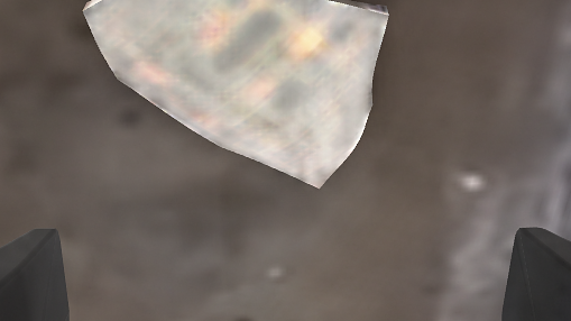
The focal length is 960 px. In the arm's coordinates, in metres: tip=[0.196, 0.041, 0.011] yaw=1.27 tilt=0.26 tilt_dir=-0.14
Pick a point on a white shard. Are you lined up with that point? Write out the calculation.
White shard: pixel (289, 86)
Spot straight below the gripper: (273, 119)
Gap right in the picture ~ 0.002 m
Gap up in the picture ~ 0.006 m
Picture right, in the arm's axes = (cos(yaw), sin(yaw)) = (cos(1.27), sin(1.27)) = (0.296, 0.955)
Picture up, in the arm's axes = (-sin(yaw), cos(yaw)) = (-0.955, 0.296)
Move = gap right * picture right + gap up * picture up = 0.002 * (0.296, 0.955) + 0.006 * (-0.955, 0.296) = (-0.005, 0.004) m
Goal = tip + move = (0.196, 0.041) + (-0.005, 0.004) = (0.191, 0.045) m
Distance to move = sqrt((-0.005)**2 + 0.004**2) = 0.006 m
Lined up (within 0.02 m)? 0.006 < 0.02, so yes
